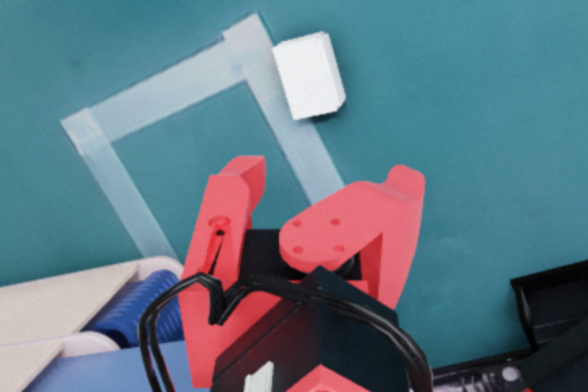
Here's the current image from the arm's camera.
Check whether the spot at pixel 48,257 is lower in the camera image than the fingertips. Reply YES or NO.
YES.
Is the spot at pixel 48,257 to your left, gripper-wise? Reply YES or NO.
YES
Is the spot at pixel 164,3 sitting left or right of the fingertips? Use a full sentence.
To reach the spot at pixel 164,3, the hand has to go left.
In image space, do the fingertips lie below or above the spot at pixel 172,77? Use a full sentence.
In the image, the fingertips are below the spot at pixel 172,77.
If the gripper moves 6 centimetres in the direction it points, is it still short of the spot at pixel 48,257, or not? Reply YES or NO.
YES
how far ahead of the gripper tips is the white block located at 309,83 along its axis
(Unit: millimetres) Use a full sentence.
The fingertips would draw even with the white block located at 309,83 after a forward move of 63 millimetres.
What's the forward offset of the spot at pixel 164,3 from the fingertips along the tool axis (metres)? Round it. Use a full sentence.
The fingertips would draw even with the spot at pixel 164,3 after a forward move of 0.10 metres.
